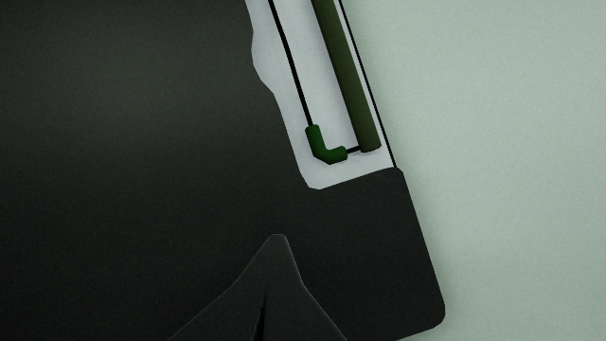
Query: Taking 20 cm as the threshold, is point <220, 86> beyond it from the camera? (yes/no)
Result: No.
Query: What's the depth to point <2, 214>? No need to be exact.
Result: 15 cm.
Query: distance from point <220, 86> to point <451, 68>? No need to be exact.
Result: 10 cm.
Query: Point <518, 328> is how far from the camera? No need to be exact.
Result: 16 cm.
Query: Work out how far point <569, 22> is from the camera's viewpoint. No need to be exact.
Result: 17 cm.
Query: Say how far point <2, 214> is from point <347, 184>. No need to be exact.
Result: 13 cm.
